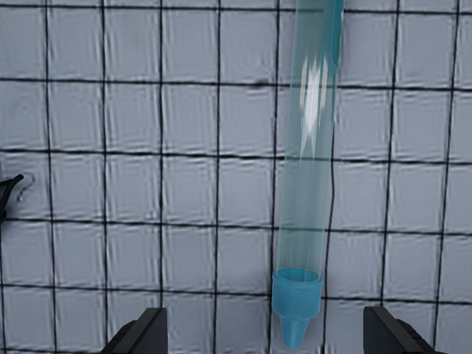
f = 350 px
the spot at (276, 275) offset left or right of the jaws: Right by 0.9 cm
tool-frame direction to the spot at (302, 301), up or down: Down
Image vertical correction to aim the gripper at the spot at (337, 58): Up
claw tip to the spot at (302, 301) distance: 7.6 cm
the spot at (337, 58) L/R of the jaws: Right
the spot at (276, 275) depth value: 22.5 cm
